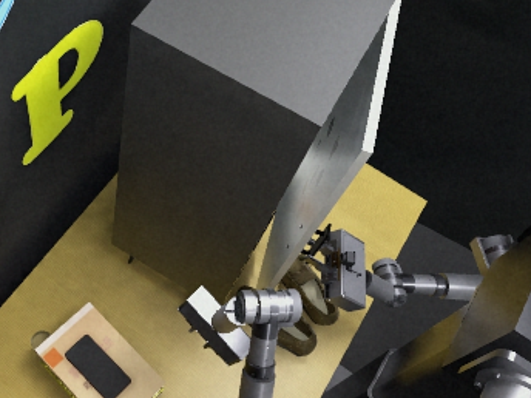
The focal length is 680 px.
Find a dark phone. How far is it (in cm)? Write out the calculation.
Location: (110, 383)
Edges: (75, 344), (121, 393)
Apparent size = √((121 - 75)² + (393 - 344)²) = 67 px
Actual size ≈ 15.5 cm
Depth = focal length × actual size / apparent size = 680 × 15.5 / 67 = 157.3 cm
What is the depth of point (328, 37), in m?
1.038
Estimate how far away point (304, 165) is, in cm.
153.3
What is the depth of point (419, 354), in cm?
153.9
